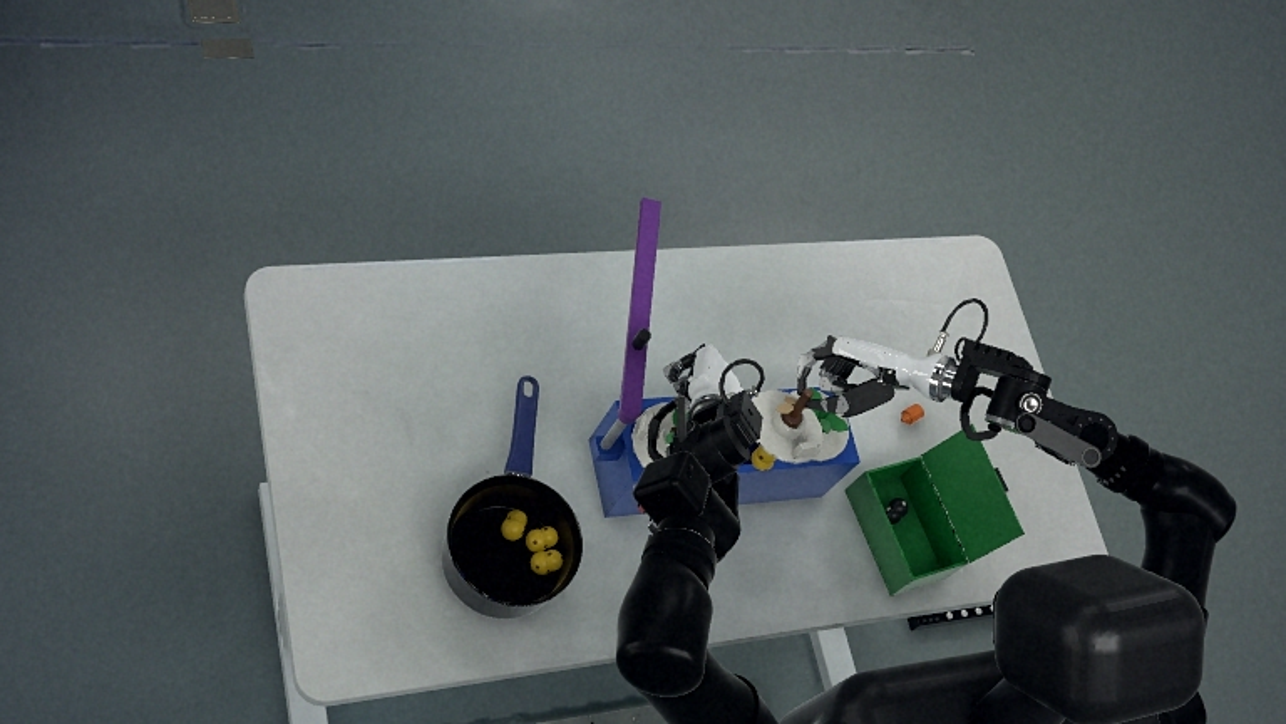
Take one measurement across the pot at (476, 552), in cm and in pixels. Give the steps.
Actual size ≈ 14.7 cm
Opposite edges: (478, 481), (582, 534)
Apparent size = √((582 - 478)² + (534 - 481)²) = 117 px
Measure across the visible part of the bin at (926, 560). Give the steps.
Actual size ≈ 20.9 cm
Opposite edges: (867, 541), (1004, 481)
Apparent size = √((1004 - 867)² + (541 - 481)²) = 150 px
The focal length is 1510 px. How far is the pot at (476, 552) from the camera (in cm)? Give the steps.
Depth = focal length · actual size / apparent size = 1510 · 14.7 / 117 = 189.7 cm
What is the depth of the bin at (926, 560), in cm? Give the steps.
Depth = focal length · actual size / apparent size = 1510 · 20.9 / 150 = 210.4 cm
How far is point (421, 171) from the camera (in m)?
3.067
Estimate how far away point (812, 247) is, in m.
2.339
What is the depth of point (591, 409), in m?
2.094
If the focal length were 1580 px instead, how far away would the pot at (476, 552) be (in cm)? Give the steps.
Depth = focal length · actual size / apparent size = 1580 · 14.7 / 117 = 198.5 cm
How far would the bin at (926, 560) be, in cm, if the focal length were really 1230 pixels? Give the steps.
Depth = focal length · actual size / apparent size = 1230 · 20.9 / 150 = 171.4 cm
